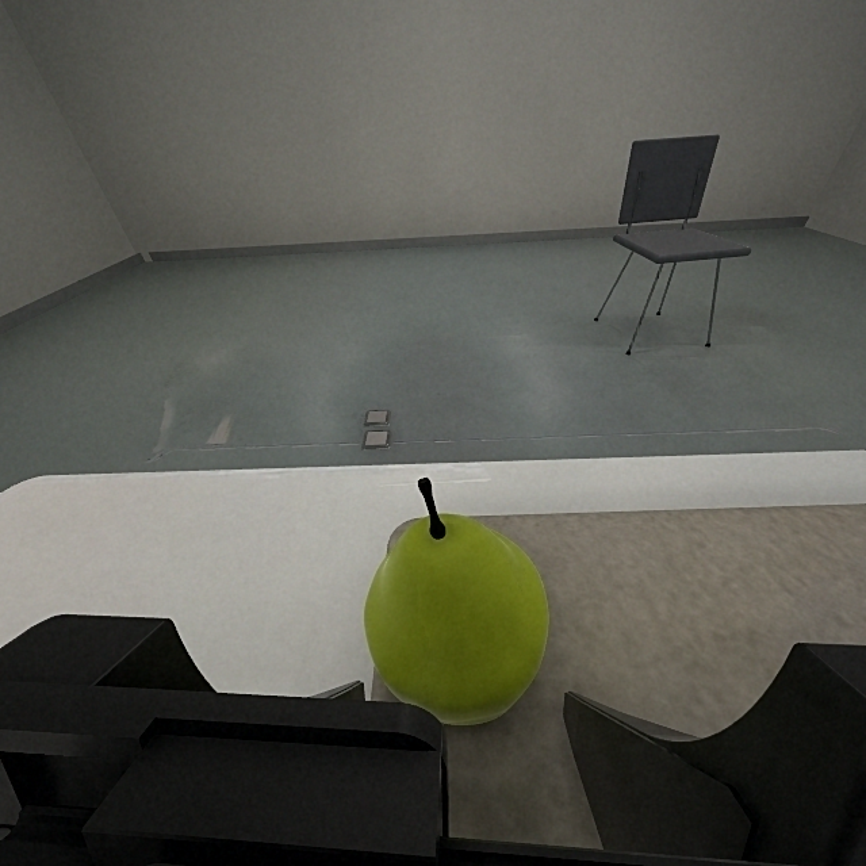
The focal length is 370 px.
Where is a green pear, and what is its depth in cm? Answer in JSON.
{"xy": [464, 579], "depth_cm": 11.4}
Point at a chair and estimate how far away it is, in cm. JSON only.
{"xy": [662, 257], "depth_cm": 162.0}
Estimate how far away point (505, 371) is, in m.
1.857
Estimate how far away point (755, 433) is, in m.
1.425
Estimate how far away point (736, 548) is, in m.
0.192
